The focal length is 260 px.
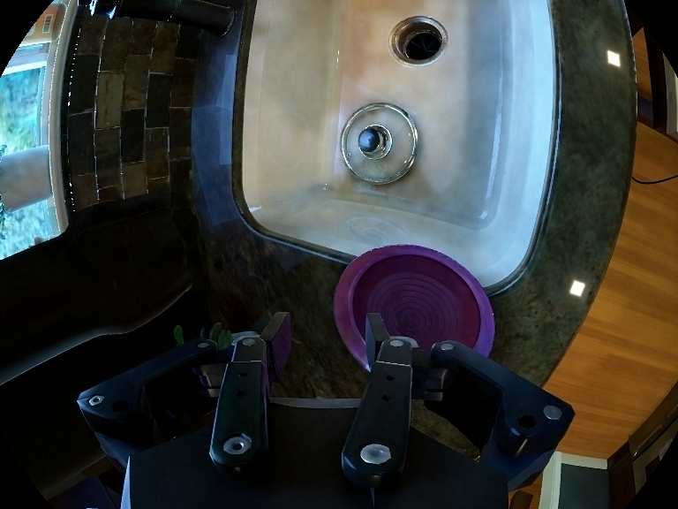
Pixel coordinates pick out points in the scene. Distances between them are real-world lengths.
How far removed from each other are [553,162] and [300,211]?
383mm

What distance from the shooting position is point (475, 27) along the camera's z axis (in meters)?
0.292

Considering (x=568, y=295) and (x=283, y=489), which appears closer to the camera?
(x=283, y=489)

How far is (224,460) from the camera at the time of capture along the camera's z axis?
34mm

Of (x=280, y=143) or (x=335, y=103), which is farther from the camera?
(x=335, y=103)

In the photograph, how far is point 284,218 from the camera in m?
0.424

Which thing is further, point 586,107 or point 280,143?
point 280,143

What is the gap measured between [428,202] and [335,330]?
267mm

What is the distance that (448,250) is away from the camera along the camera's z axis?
12.47 inches

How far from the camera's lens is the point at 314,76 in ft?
1.400

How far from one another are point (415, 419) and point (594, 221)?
13.63 inches

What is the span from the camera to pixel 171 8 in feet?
0.646

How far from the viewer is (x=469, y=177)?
388 mm

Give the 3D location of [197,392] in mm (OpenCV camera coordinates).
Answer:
(-59, 58, 88)

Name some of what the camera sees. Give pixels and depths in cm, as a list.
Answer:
- glass pot lid [388,140]: 41.7 cm
- sink drain [424,50]: 40.0 cm

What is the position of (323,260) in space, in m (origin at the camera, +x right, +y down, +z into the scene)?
(-0.019, 0.007, 0.330)

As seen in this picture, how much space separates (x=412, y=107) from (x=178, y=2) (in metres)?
0.424

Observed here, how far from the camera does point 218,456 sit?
0.114 feet
